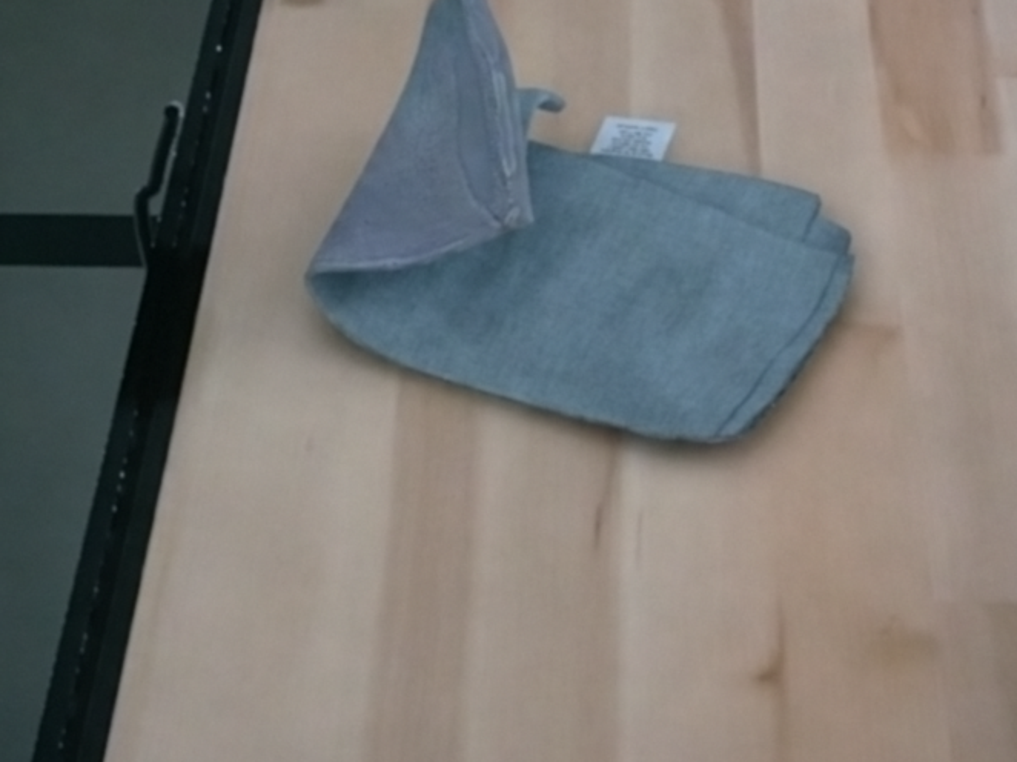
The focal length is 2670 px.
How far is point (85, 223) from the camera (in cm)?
226.0
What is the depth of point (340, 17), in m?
1.009
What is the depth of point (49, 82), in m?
2.424
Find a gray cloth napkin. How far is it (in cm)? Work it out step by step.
Location: (440, 203)
Edges: (384, 130), (778, 399)
Size in pixels = √((778 - 384)² + (399 - 130)²) = 477 px
Real size ≈ 16.1 cm
Distance from the camera = focal length · real size / size in pixels = 2670 · 16.1 / 477 = 90.1 cm
